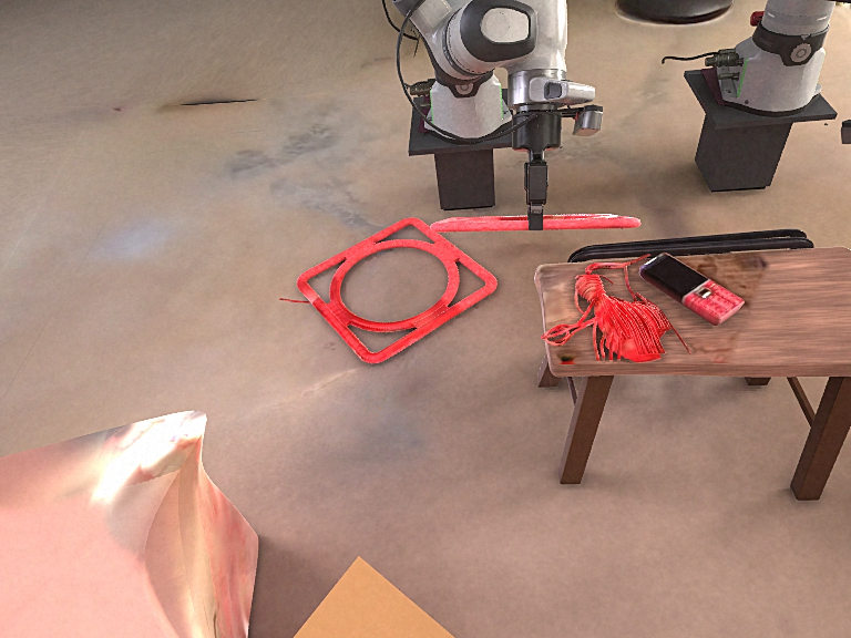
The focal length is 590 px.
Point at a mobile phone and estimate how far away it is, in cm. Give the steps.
Location: (673, 270)
Edge pixels: (649, 261), (732, 315)
Span in pixels = √((732 − 649)² + (315 − 261)²) = 99 px
Physical span ≈ 12.1 cm
Distance = focal length × physical span / span in pixels = 590 × 12.1 / 99 = 72.1 cm
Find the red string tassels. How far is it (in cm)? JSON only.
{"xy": [645, 330], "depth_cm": 70.4}
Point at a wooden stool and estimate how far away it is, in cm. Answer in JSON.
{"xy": [796, 284], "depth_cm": 74.3}
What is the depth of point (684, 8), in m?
1.978
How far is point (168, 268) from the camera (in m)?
1.407
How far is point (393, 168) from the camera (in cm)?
158.6
